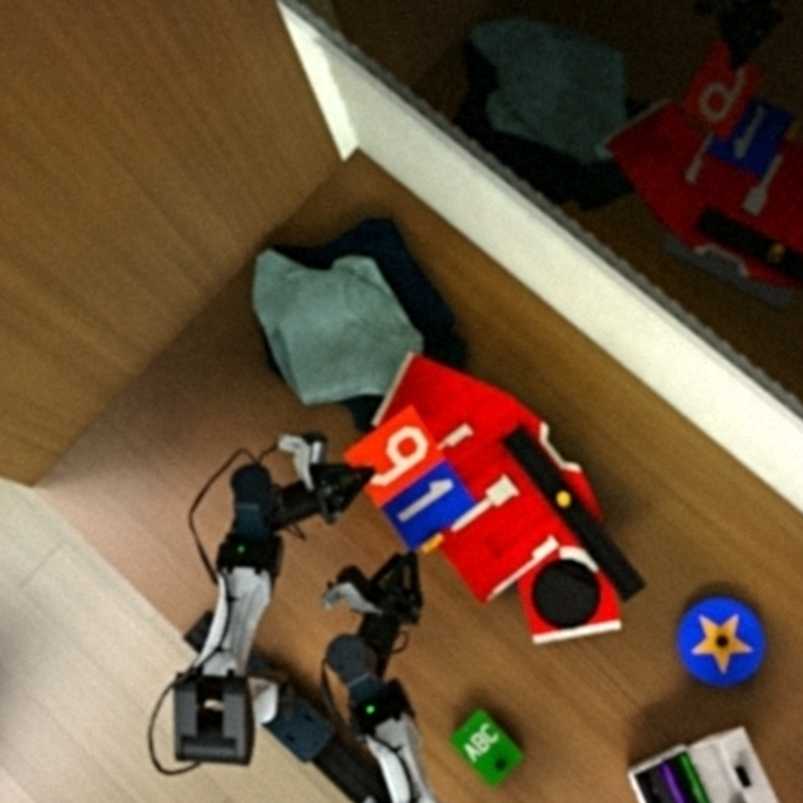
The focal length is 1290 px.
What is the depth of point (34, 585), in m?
2.876
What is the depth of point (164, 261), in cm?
199.3
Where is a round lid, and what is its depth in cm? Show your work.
Pixel: (709, 633)
Opposite edges: (689, 611), (751, 672)
Size in pixels = sqrt((751 - 689)^2 + (672 - 611)^2) = 87 px
True size: about 13.0 cm
Depth = focal length * true size / size in pixels = 1290 * 13.0 / 87 = 192.8 cm
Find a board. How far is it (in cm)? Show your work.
Pixel: (513, 555)
Opposite edges: (449, 559), (551, 448)
Size in pixels = sqrt((551 - 449)^2 + (559 - 448)^2) = 151 px
True size: about 23.3 cm
Depth = focal length * true size / size in pixels = 1290 * 23.3 / 151 = 199.1 cm
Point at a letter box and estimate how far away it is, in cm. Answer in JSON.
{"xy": [492, 751], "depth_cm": 196.1}
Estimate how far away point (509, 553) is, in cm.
197.0
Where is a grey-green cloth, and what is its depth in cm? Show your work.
Pixel: (316, 337)
Opposite edges: (270, 348), (391, 292)
Size in pixels = sqrt((391 - 270)^2 + (348 - 292)^2) = 133 px
True size: about 22.1 cm
Depth = focal length * true size / size in pixels = 1290 * 22.1 / 133 = 214.4 cm
